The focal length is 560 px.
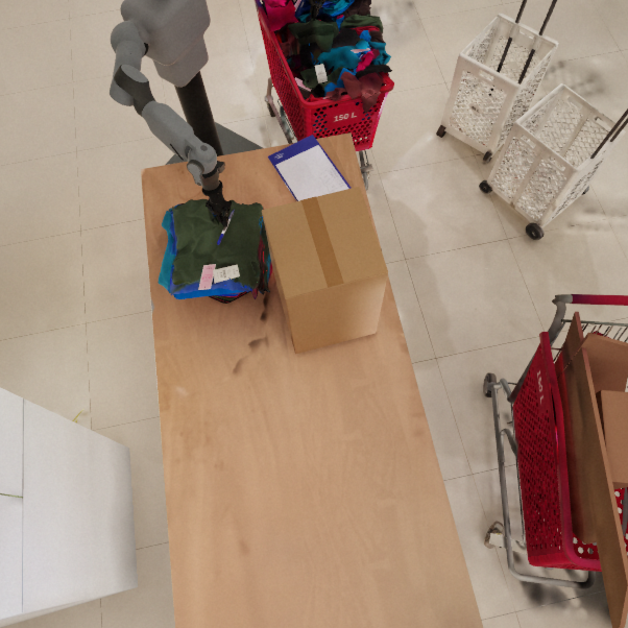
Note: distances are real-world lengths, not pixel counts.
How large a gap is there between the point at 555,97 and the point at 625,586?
2.394 m

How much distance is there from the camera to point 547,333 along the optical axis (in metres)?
2.037

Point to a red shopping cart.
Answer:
[526, 416]

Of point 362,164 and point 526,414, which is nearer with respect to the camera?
point 526,414

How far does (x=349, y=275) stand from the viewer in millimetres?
1678

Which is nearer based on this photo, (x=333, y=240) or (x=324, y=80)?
(x=333, y=240)

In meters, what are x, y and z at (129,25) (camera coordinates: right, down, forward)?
(-0.668, -1.046, 2.041)

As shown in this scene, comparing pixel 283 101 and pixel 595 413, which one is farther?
pixel 283 101

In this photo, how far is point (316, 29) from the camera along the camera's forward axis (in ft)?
7.953

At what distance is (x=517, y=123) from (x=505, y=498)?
1795 mm

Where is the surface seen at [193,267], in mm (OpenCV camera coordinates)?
(-451, -174, 2097)

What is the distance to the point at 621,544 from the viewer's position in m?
1.579

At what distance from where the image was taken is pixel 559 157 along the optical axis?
8.914ft

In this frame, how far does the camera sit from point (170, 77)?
2365 millimetres

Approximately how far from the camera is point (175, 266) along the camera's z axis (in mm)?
2106

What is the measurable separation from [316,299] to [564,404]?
3.206 feet

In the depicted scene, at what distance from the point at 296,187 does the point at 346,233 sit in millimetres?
778

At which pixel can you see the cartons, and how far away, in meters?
(612, 437), 1.738 meters

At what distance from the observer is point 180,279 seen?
2072mm

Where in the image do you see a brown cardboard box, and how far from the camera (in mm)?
(323, 268), 1689 mm
